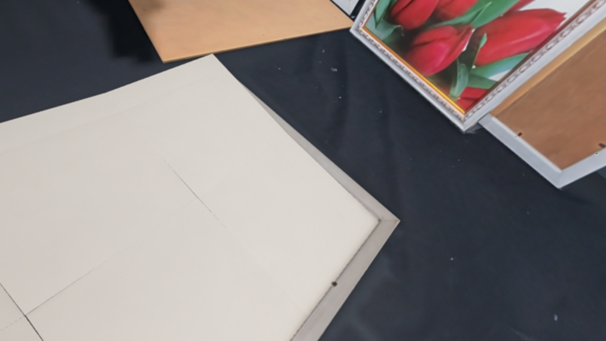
Work out how far point <93, 182> is from the camera's viewpoint. (Unit: cm)

24.0

From where this photo was taken, how far away is point <218, 208>, in cm?

27.0

Is point <3, 143> nearer to the camera than point <440, 107>, or the other way round?

point <3, 143>

What's the distance from my viewpoint to point <548, 86>, in cm?

38.4

What distance separates point <548, 86> from point <223, 295>, in cm?

57.5

How far back from the lens is point <520, 23>, in cm?

35.2

Taking 10 centimeters as the threshold, is point <223, 295> beyond it from the camera? (yes/no)

yes

